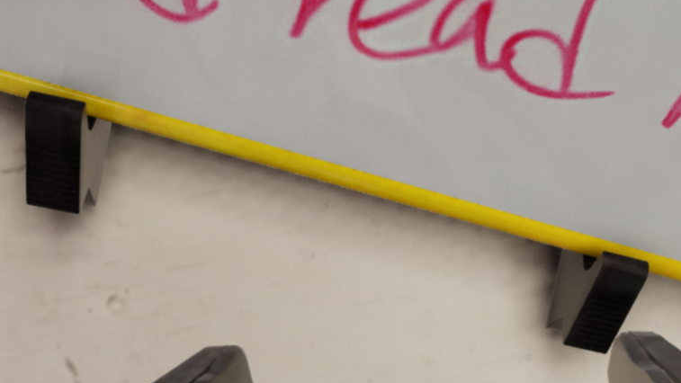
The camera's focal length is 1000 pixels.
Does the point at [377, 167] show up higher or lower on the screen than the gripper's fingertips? In the picture, the point at [377, 167] appears higher than the gripper's fingertips.
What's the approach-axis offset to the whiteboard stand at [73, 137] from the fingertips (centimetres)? Looks like 9.5 cm.
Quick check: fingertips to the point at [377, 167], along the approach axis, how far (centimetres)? Looks like 10.0 cm.
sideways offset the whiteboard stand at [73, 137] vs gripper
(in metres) Just about 0.083 m left.
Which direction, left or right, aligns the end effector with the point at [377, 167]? Left, judging by the image.
